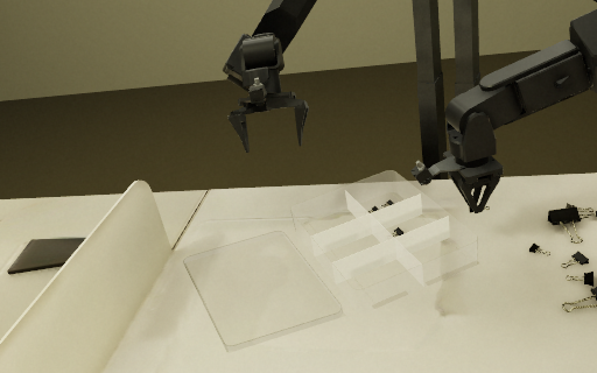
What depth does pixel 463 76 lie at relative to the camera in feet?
4.61

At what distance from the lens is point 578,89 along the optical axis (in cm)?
91.8

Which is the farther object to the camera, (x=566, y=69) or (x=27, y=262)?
(x=27, y=262)

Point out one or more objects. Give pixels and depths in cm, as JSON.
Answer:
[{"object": "extra large black clip", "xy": [573, 212], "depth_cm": 108.2}, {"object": "clear plastic container", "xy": [446, 244], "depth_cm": 109.5}]

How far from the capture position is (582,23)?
34.76 inches

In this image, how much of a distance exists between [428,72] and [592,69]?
58.3cm

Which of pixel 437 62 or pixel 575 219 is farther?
pixel 437 62

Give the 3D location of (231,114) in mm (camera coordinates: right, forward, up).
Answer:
(-127, 1112, 135)

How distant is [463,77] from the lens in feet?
4.62

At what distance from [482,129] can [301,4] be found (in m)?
0.56

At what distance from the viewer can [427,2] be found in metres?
1.35

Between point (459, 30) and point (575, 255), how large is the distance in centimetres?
59.9

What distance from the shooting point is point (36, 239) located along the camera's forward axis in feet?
4.43

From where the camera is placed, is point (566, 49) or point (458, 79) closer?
point (566, 49)

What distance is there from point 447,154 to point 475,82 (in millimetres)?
452

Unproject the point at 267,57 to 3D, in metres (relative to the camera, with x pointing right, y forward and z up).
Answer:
(-0.057, 1.079, 0.236)

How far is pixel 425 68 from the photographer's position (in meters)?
1.44

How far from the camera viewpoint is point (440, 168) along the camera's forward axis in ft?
3.26
